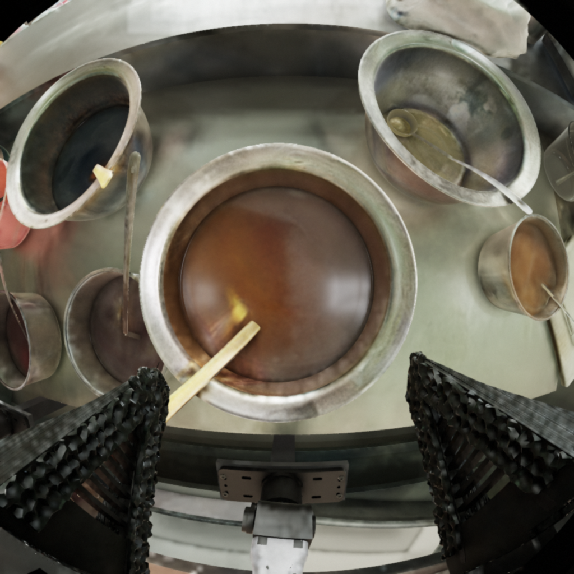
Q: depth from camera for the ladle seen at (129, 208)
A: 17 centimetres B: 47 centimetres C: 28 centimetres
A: C
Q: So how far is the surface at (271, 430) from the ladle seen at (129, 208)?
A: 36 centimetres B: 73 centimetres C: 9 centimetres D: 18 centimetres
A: A
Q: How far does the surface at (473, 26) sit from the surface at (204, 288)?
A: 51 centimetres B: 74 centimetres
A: A
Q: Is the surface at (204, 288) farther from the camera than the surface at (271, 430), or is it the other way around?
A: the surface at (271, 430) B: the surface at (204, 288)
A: A
